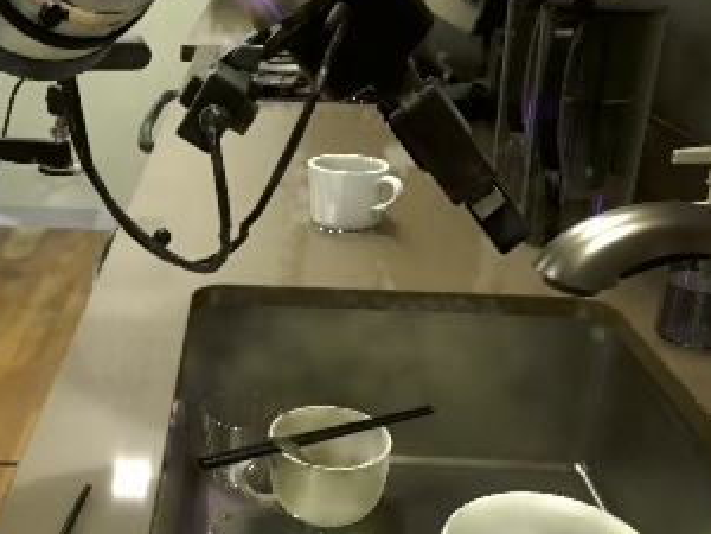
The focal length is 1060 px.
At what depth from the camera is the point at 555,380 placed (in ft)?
3.51

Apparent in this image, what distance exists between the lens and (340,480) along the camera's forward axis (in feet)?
2.99

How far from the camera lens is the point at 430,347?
104.9 centimetres

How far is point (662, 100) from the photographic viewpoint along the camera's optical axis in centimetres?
136.0

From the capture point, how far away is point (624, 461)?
1.00 metres

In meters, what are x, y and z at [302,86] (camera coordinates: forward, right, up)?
(2.036, -0.105, 0.343)

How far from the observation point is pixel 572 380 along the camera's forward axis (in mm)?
1071

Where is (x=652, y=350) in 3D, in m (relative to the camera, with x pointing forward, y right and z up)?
(0.927, 0.245, -0.071)

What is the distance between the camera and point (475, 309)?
1.03 m

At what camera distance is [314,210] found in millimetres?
1199

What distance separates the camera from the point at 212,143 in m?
0.50
